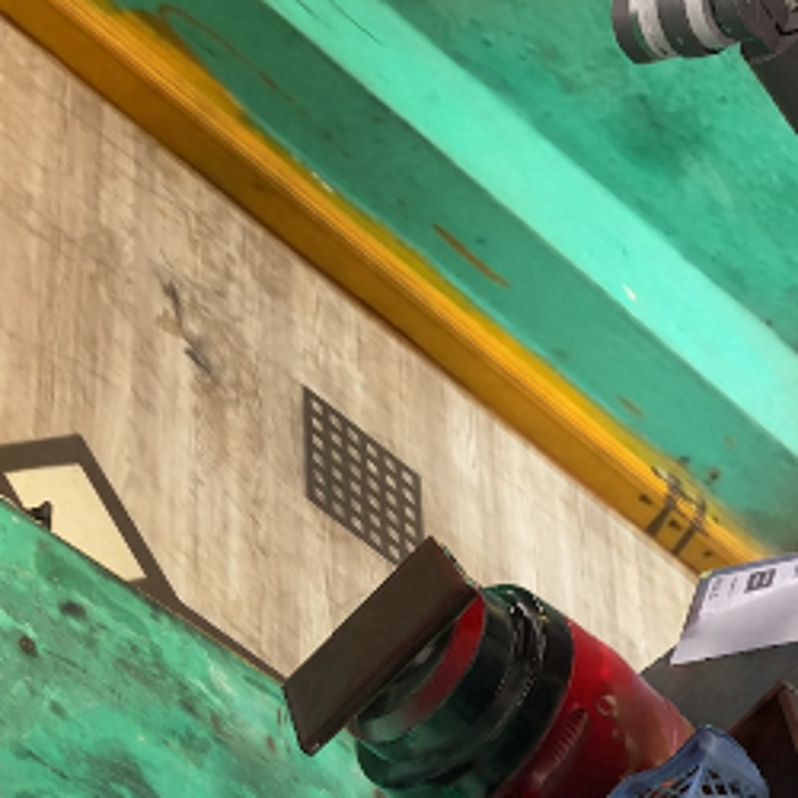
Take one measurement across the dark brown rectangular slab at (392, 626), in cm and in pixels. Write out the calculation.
Physical size ≈ 18.2 cm
Edge pixels: (293, 726), (458, 561)
Size in the image = √((458 - 293)² + (726 - 561)²) = 233 px
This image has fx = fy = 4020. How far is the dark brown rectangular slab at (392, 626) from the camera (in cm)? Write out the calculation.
Depth = focal length × physical size / size in the image = 4020 × 18.2 / 233 = 314.0 cm
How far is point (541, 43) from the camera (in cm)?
433.6
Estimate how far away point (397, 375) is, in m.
4.233
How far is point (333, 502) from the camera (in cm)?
396.2
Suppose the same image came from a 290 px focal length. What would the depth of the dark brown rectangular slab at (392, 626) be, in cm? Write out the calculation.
Depth = focal length × physical size / size in the image = 290 × 18.2 / 233 = 22.7 cm
